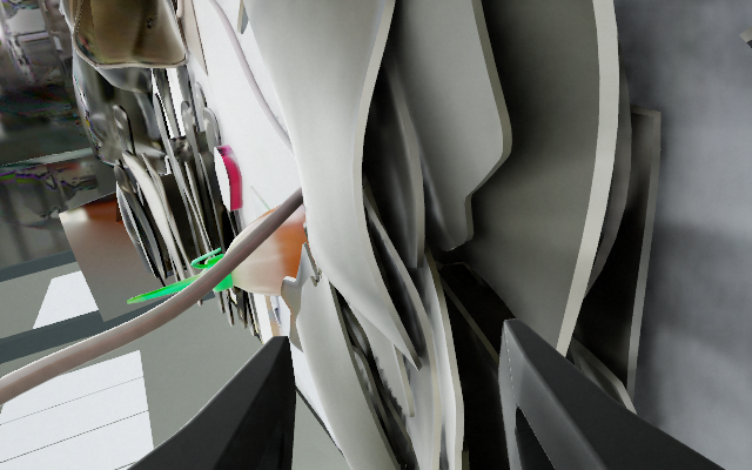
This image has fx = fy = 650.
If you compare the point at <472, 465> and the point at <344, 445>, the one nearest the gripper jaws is the point at <472, 465>.
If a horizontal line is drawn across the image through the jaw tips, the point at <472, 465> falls below it.
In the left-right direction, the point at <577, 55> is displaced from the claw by 4 cm right.
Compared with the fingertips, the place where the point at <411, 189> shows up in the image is higher.
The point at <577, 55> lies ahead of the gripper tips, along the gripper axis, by 5 cm.
